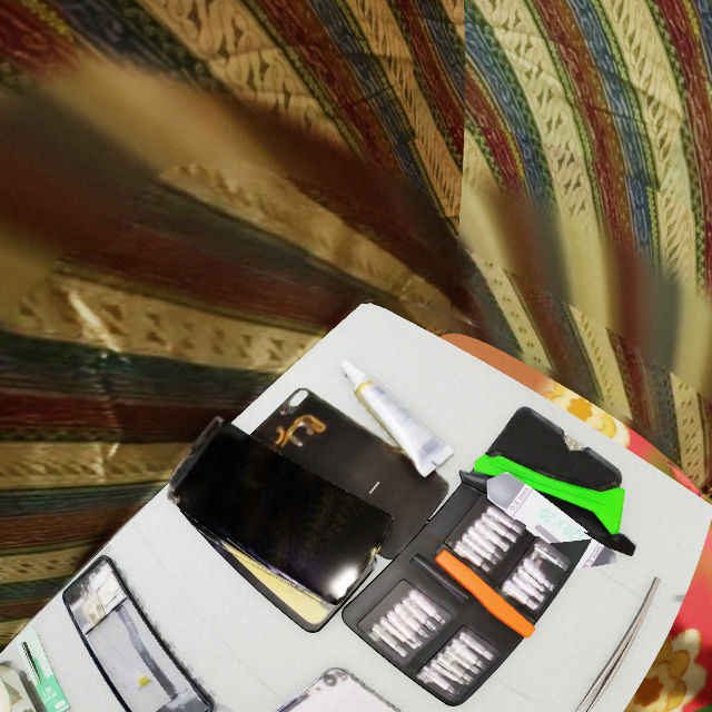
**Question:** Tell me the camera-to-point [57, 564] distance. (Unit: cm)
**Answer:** 18.7 centimetres

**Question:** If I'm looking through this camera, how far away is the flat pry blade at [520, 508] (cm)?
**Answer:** 20.7 centimetres

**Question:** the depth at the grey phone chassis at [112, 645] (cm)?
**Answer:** 16.6 centimetres

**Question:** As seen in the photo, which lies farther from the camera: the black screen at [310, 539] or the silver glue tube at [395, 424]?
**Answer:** The silver glue tube

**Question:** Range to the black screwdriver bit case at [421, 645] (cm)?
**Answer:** 16.4 centimetres

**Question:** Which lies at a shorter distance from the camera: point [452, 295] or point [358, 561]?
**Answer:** Point [358, 561]

